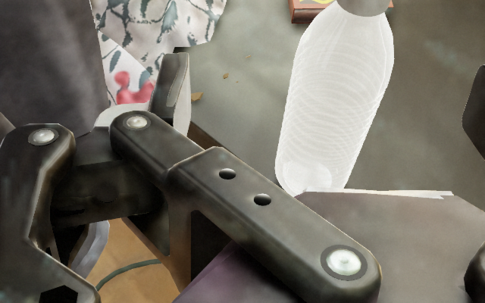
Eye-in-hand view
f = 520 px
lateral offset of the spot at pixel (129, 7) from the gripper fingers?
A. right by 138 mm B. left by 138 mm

B. left by 138 mm

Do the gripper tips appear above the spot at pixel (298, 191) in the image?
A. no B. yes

B. yes

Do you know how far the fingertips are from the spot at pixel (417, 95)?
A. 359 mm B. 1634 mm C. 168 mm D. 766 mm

A. 359 mm

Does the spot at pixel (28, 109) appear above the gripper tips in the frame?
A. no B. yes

A. no

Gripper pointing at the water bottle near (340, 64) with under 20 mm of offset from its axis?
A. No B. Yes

A. No

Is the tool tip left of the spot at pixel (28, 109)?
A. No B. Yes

A. No

